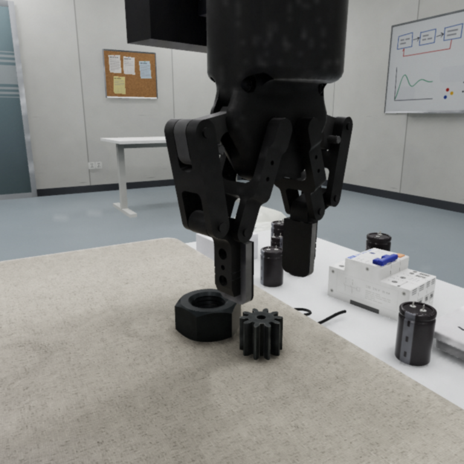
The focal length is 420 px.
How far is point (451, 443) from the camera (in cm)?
21.6
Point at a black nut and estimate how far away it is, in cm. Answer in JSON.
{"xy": [200, 317], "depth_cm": 30.7}
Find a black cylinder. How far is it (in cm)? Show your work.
Location: (414, 339)
Edge pixels: (411, 365), (419, 302)
Apparent span = √((419 − 411)² + (365 − 302)²) = 64 px
Physical span ≈ 5.5 cm
Distance = focal length × physical span ÷ apparent span = 420 × 5.5 ÷ 64 = 36.1 cm
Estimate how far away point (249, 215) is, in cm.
22.7
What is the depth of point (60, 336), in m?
0.323
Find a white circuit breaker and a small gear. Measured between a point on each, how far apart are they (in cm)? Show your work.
White circuit breaker: pixel (352, 284), depth ≈ 48.2 cm
Small gear: pixel (261, 330), depth ≈ 28.9 cm
Difference across the image ≈ 11.7 cm
Depth difference = 48.2 − 28.9 = 19.3 cm
Straight-line distance = √(difference across the image² + depth difference²) = √(11.7² + 19.3²) = 22.6 cm
